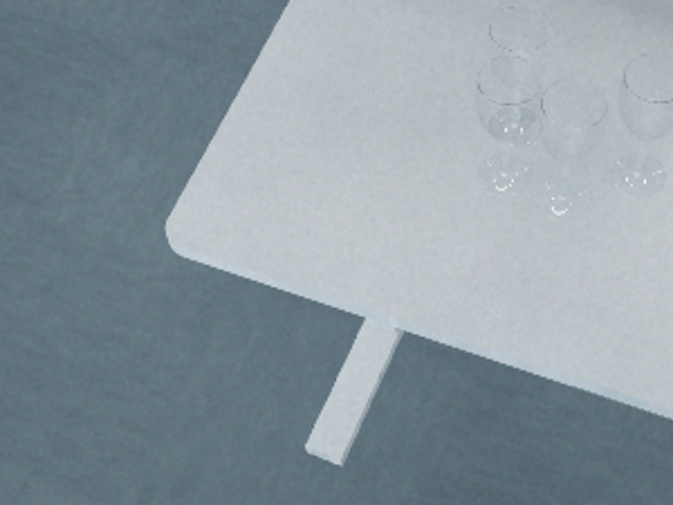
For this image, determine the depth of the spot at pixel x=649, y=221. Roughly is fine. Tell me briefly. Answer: Depth: 5 ft.
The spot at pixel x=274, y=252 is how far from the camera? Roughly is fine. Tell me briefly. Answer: About 5 ft.
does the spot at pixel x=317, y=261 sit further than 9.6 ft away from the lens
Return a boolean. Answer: false
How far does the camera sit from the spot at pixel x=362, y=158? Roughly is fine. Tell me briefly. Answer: Maybe 5 ft.
